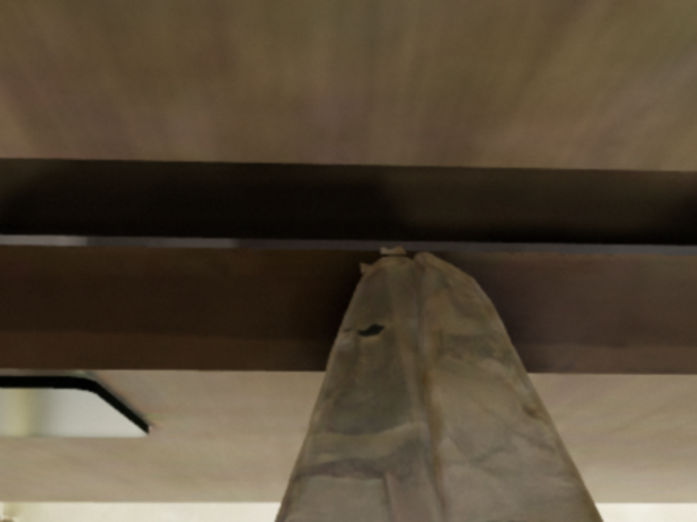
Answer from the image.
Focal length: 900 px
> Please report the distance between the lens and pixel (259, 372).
12.5 centimetres
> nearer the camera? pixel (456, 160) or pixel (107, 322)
pixel (456, 160)
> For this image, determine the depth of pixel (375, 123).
9.0 centimetres
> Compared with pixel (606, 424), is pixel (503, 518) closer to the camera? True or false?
true
